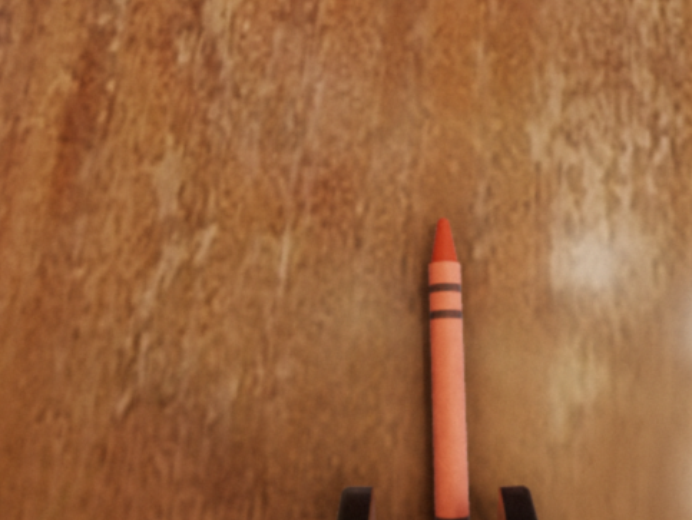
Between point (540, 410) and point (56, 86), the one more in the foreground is point (540, 410).
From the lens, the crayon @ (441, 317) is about sixteen centimetres away.
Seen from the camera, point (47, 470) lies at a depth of seventeen centimetres.
